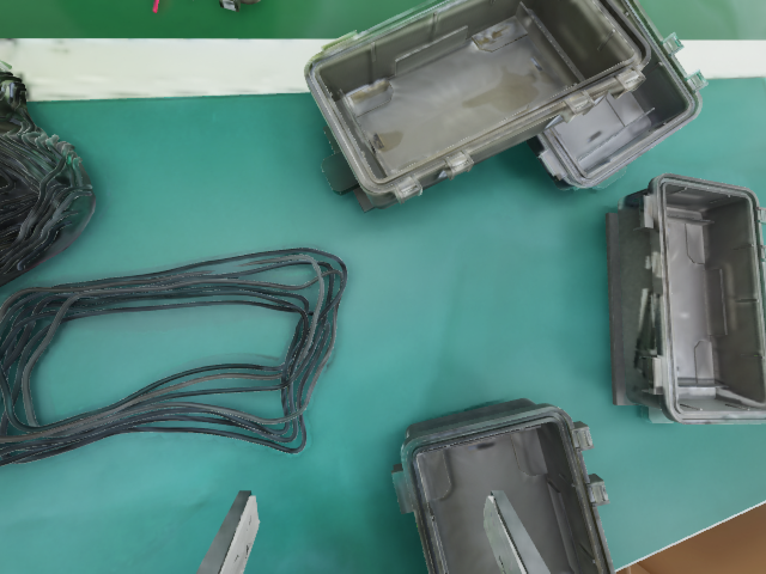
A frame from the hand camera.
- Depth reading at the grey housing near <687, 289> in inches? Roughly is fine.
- 10 in.
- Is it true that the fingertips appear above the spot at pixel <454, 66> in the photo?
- No.
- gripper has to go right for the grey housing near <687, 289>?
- yes
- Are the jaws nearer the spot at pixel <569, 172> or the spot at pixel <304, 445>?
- The spot at pixel <304, 445> is closer.
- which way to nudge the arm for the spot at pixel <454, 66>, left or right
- Should be right.
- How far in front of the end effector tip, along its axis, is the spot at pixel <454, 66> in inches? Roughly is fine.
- About 6 in.
